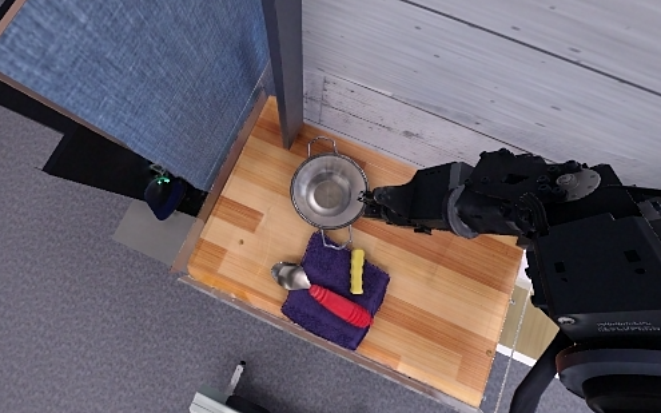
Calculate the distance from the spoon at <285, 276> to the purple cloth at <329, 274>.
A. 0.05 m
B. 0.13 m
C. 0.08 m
A
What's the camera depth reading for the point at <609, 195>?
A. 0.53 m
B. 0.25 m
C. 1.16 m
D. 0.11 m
D
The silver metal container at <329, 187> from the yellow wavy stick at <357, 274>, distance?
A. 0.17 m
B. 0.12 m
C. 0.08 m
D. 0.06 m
B
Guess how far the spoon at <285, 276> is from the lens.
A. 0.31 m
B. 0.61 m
A
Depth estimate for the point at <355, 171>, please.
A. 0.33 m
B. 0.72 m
A
